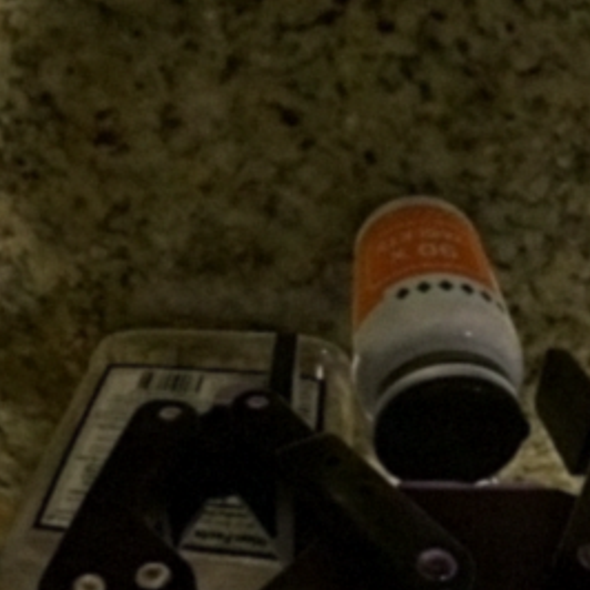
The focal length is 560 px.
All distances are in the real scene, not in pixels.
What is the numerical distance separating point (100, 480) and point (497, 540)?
0.226ft

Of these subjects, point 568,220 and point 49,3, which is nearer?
point 49,3

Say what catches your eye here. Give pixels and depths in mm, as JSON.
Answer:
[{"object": "pill bottle", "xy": [420, 247], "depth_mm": 170}]

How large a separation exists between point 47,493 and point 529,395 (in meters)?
0.222

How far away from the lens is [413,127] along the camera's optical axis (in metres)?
0.195

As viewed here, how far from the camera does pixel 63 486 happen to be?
171 mm

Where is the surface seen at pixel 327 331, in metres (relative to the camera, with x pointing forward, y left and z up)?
(0.247, -0.014, -0.016)

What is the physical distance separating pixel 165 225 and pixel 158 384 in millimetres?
65

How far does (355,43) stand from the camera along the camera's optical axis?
7.10 inches

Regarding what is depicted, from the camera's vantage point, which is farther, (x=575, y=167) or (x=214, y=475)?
(x=575, y=167)

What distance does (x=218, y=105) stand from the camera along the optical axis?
19.7cm

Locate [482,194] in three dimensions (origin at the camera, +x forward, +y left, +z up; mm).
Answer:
(205, -72, 40)

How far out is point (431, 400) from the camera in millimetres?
125

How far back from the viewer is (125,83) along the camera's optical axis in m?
0.194

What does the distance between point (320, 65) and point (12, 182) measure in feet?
0.456

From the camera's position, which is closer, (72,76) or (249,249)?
(72,76)

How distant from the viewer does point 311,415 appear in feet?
0.659

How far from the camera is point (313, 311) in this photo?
242 millimetres
